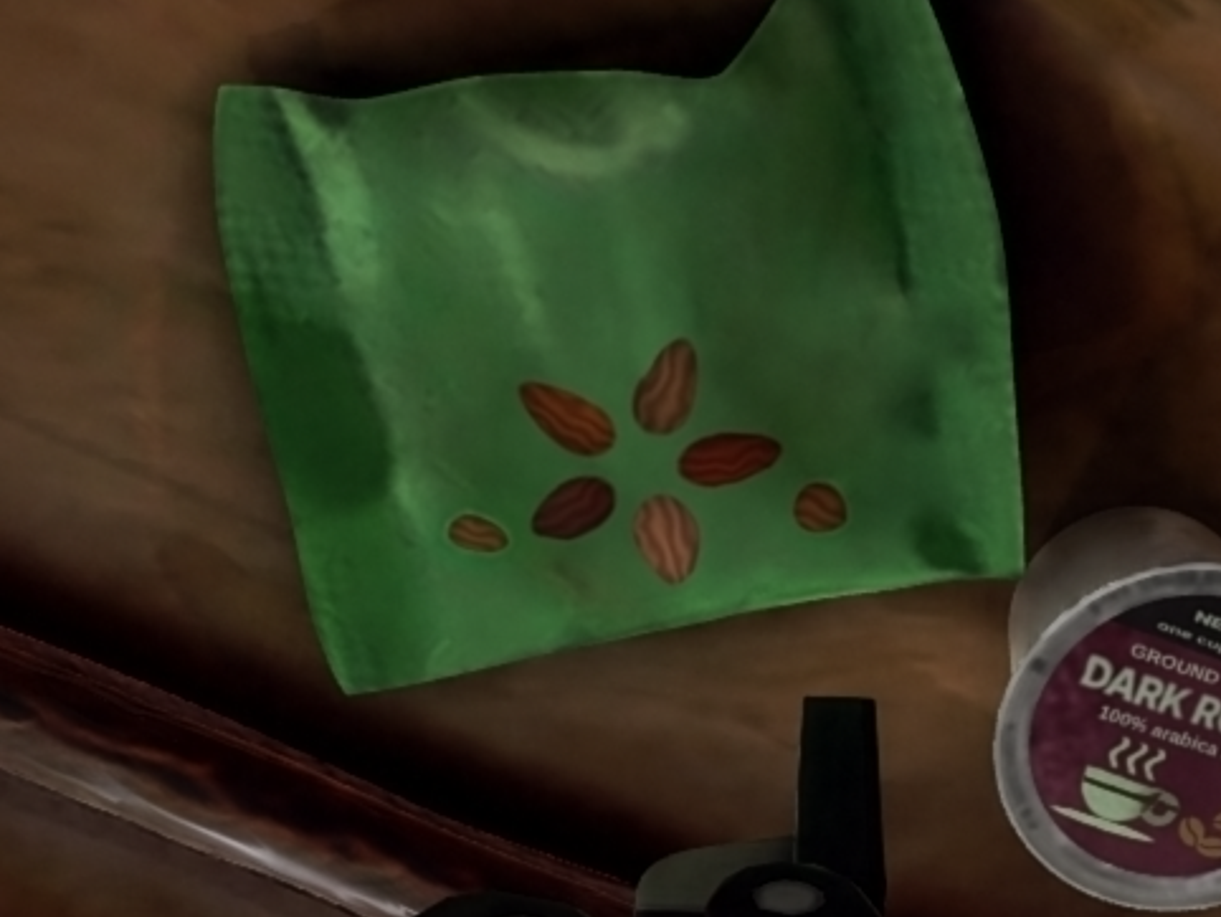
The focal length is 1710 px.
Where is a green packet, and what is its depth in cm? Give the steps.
Position in the image: (621, 396)
Endpoints: (258, 407), (997, 222)
Span in the image = sqrt((997 - 258)^2 + (407 - 222)^2) = 762 px
Physical span ≈ 10.5 cm
Distance = focal length * physical span / span in the image = 1710 * 10.5 / 762 = 23.6 cm
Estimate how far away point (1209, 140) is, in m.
0.23
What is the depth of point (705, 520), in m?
0.24
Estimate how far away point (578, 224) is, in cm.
22.1
